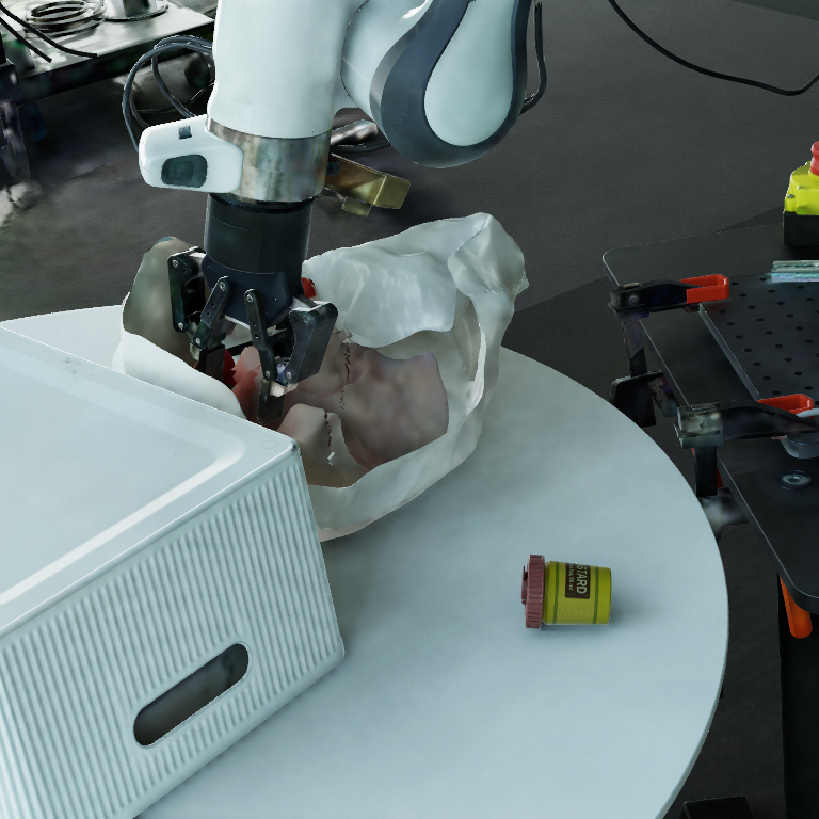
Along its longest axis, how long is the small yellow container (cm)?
5.8

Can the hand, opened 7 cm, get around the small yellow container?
yes

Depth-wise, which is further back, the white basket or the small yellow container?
small yellow container

